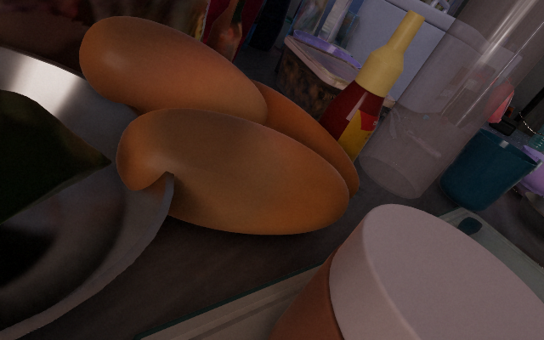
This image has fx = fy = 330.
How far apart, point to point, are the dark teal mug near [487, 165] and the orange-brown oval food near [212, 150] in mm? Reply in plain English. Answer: About 392mm.
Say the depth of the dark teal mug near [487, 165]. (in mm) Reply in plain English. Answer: Looks like 421mm.
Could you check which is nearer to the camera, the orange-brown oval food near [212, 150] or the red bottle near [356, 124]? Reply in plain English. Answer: The orange-brown oval food is closer to the camera.
